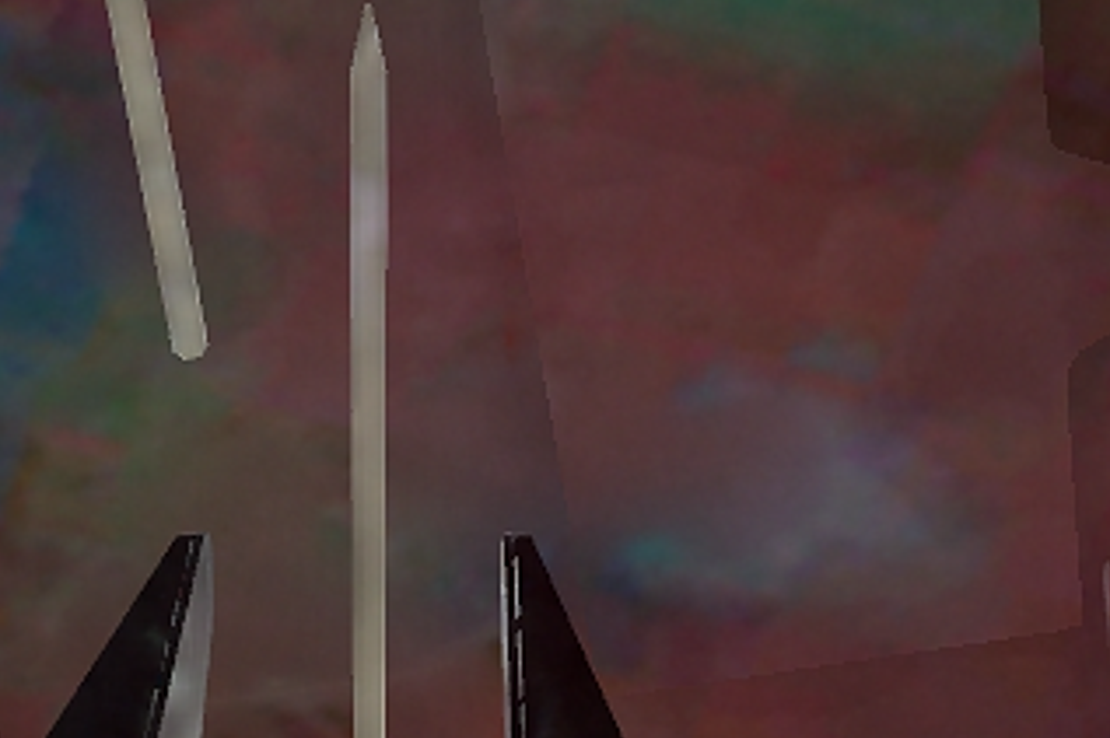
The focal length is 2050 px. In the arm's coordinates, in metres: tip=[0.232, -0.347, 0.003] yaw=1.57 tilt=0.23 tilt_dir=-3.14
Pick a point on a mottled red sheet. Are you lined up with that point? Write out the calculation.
Mottled red sheet: pixel (838, 159)
Where the gripper would land: (365, 473)
Gap right in the picture: about 0.034 m
Gap up in the picture: about 0.025 m
Picture right, in the arm's axes = (cos(yaw), sin(yaw)) = (cos(1.57), sin(1.57)) = (0.001, 1.000)
Picture up, in the arm's axes = (-sin(yaw), cos(yaw)) = (-1.000, 0.001)
Move = gap right * picture right + gap up * picture up = 0.034 * (0.001, 1.000) + 0.025 * (-1.000, 0.001) = (-0.025, 0.034) m
New position = tip + move = (0.232, -0.347) + (-0.025, 0.034) = (0.207, -0.313) m
Distance to move = sqrt((-0.025)^2 + 0.034^2) = 0.042 m
Lined up (within 0.02 m)? 0.042 >= 0.02, so no
